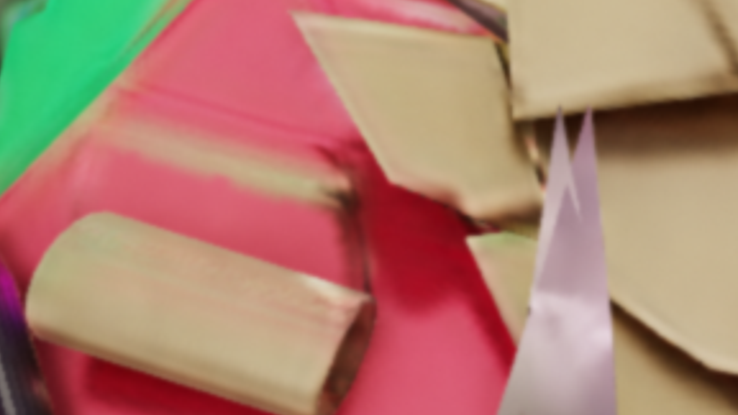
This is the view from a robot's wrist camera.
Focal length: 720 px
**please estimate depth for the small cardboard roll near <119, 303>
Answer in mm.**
178

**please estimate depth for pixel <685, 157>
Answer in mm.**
204

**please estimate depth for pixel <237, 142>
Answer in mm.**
228

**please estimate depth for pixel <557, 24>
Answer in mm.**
206

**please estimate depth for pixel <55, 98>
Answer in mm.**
244

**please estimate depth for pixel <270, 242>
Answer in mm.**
216

